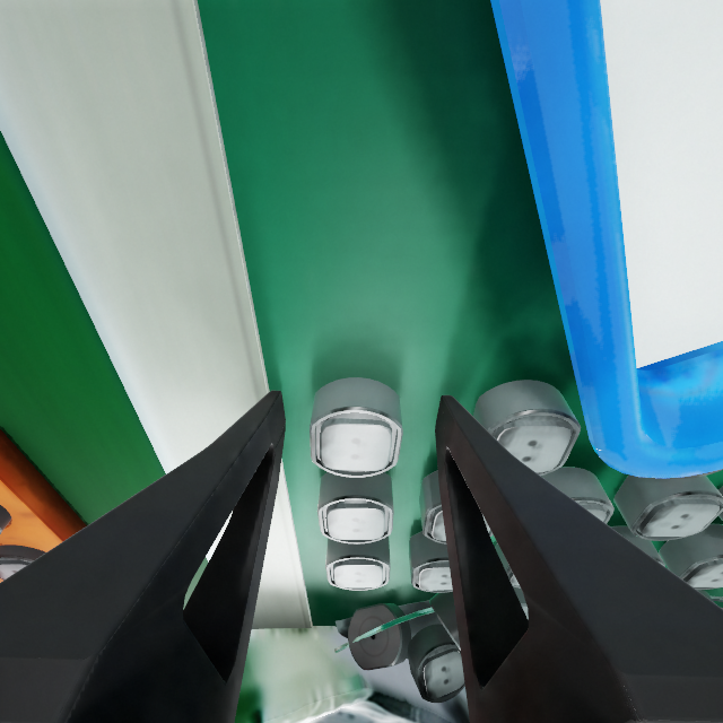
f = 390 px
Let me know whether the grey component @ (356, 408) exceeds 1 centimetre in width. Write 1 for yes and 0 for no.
1
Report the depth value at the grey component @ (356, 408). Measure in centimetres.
9.6 centimetres
